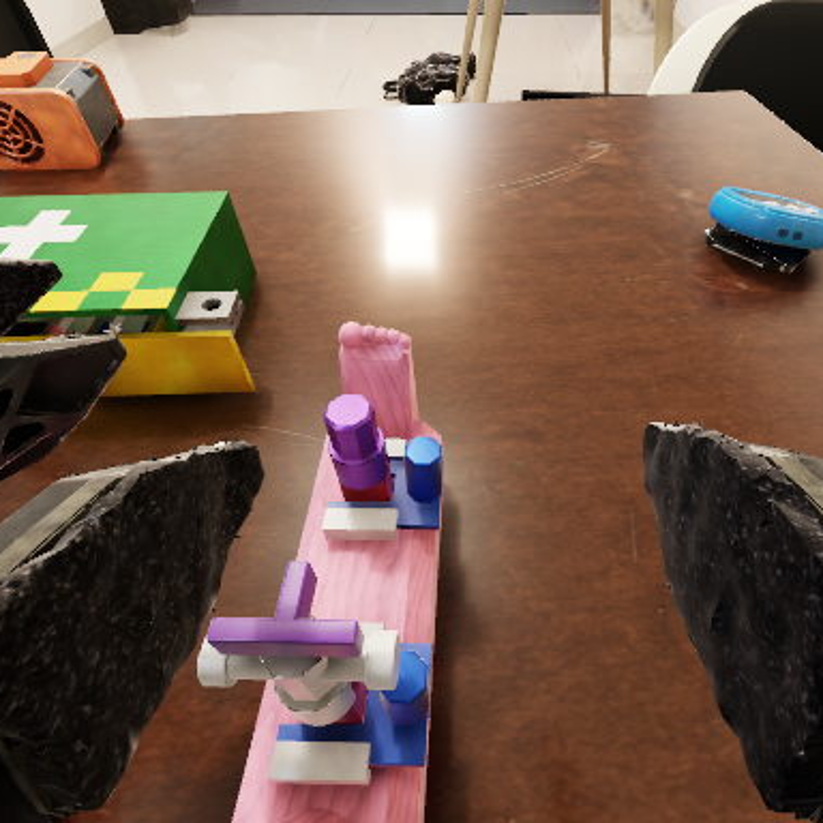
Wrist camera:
distance, fingertips to the purple stepped cylinder near [363, 440]	7.0 centimeters
sideways alignment to the blue forked slider near [388, 721]	1.7 centimeters to the left
L/R of the point at [108, 288] w.r.t. gripper	Left
